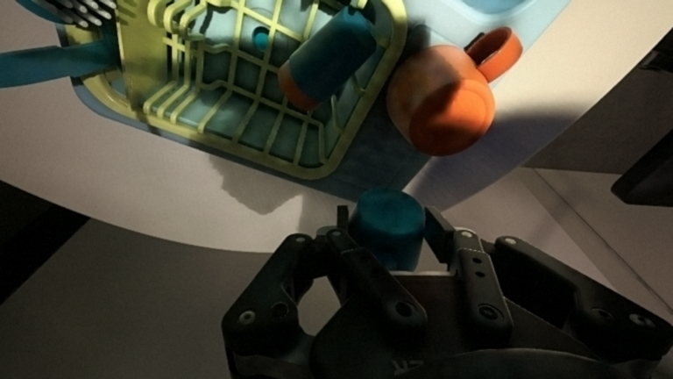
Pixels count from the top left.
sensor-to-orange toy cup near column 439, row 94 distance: 120 mm
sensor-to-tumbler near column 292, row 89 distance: 178 mm
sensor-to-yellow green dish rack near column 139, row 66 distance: 161 mm
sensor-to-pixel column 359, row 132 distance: 182 mm
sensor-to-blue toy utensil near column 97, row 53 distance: 142 mm
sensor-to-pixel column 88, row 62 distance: 140 mm
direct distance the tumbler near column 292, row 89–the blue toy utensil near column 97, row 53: 116 mm
